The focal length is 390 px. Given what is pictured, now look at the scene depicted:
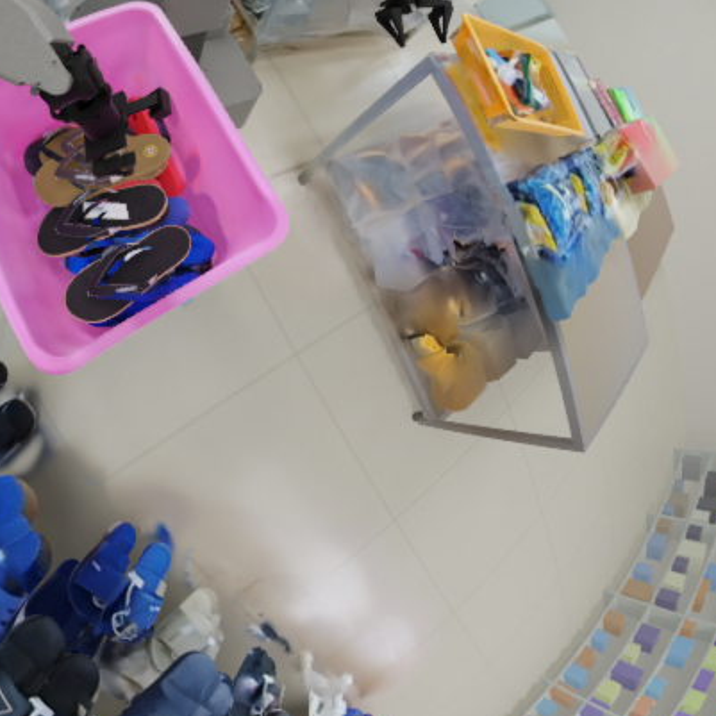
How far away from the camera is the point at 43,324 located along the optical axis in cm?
40.7

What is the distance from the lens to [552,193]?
2.379ft

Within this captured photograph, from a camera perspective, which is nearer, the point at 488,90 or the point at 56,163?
the point at 56,163

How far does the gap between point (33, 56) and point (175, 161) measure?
0.370m

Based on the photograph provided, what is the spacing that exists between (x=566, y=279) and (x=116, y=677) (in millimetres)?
1281

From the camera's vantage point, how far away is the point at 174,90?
48.7 cm

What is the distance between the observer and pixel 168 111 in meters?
0.418

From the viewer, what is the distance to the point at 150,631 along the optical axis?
0.653 metres

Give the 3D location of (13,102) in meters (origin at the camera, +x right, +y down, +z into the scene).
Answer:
(-0.595, -0.438, 0.373)

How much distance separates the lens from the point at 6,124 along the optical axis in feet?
1.304

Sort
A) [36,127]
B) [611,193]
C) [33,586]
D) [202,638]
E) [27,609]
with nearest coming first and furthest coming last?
1. [33,586]
2. [27,609]
3. [36,127]
4. [202,638]
5. [611,193]

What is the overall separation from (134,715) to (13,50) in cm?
84.5

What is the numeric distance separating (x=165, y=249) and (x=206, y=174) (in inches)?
6.03

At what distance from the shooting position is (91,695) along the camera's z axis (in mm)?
323

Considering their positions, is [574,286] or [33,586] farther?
[574,286]

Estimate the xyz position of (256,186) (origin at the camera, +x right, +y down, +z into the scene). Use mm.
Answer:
(-143, -242, 499)

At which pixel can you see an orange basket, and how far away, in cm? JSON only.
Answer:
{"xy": [525, 81], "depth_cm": 70.1}

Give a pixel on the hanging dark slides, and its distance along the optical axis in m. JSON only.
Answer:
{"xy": [34, 640], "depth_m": 0.300}

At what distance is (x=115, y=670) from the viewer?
487 mm
